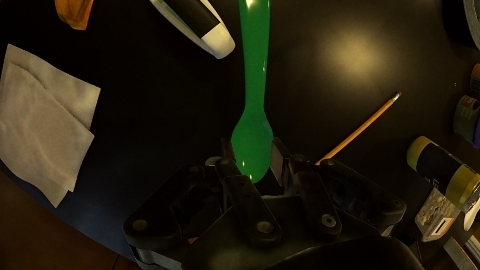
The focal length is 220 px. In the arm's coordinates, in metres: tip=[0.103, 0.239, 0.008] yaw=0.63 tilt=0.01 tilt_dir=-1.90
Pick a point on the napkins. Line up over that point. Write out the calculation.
Napkins: pixel (47, 156)
Going straight down, the gripper lands at: (238, 118)
Offset right in the image ≈ -0.269 m
Offset up in the image ≈ -0.039 m
Image right, in the arm's axes = (cos(yaw), sin(yaw)) = (cos(0.63), sin(0.63)) = (0.808, 0.589)
Image up, in the arm's axes = (-sin(yaw), cos(yaw)) = (-0.589, 0.808)
Move = offset right × image right + offset up × image up = -0.269 × (0.808, 0.589) + (-0.039) × (-0.589, 0.808) = (-0.194, -0.190) m
Goal = tip + move = (0.103, 0.239) + (-0.194, -0.190) = (-0.091, 0.049) m
Length of the move = √((-0.194)² + (-0.190)²) = 0.272 m
Lined up already (within 0.02 m)? 0.272 ≥ 0.02, so no
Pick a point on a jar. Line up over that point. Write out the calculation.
Jar: pixel (464, 122)
Going straight down, the gripper lands at: (238, 118)
Offset right in the image ≈ 0.420 m
Offset up in the image ≈ 0.029 m
Image right, in the arm's axes = (cos(yaw), sin(yaw)) = (cos(0.63), sin(0.63)) = (0.808, 0.589)
Image up, in the arm's axes = (-sin(yaw), cos(yaw)) = (-0.589, 0.808)
Move = offset right × image right + offset up × image up = 0.420 × (0.808, 0.589) + 0.029 × (-0.589, 0.808) = (0.322, 0.271) m
Goal = tip + move = (0.103, 0.239) + (0.322, 0.271) = (0.425, 0.510) m
Length of the move = √(0.322² + 0.271²) = 0.421 m
Lined up already (within 0.02 m)? 0.421 ≥ 0.02, so no
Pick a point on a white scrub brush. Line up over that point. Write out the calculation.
White scrub brush: pixel (203, 26)
Going straight down, the gripper lands at: (238, 118)
Offset right in the image ≈ -0.035 m
Offset up in the image ≈ 0.093 m
Image right, in the arm's axes = (cos(yaw), sin(yaw)) = (cos(0.63), sin(0.63)) = (0.808, 0.589)
Image up, in the arm's axes = (-sin(yaw), cos(yaw)) = (-0.589, 0.808)
Move = offset right × image right + offset up × image up = -0.035 × (0.808, 0.589) + 0.093 × (-0.589, 0.808) = (-0.083, 0.055) m
Goal = tip + move = (0.103, 0.239) + (-0.083, 0.055) = (0.020, 0.294) m
Length of the move = √((-0.083)² + 0.055²) = 0.100 m
Lined up already (within 0.02 m)? 0.100 ≥ 0.02, so no
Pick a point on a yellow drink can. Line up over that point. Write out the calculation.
Yellow drink can: pixel (433, 166)
Going straight down, the gripper lands at: (238, 118)
Offset right in the image ≈ 0.286 m
Offset up in the image ≈ -0.038 m
Image right, in the arm's axes = (cos(yaw), sin(yaw)) = (cos(0.63), sin(0.63)) = (0.808, 0.589)
Image up, in the arm's axes = (-sin(yaw), cos(yaw)) = (-0.589, 0.808)
Move = offset right × image right + offset up × image up = 0.286 × (0.808, 0.589) + (-0.038) × (-0.589, 0.808) = (0.253, 0.138) m
Goal = tip + move = (0.103, 0.239) + (0.253, 0.138) = (0.356, 0.377) m
Length of the move = √(0.253² + 0.138²) = 0.288 m
Lined up already (within 0.02 m)? 0.288 ≥ 0.02, so no
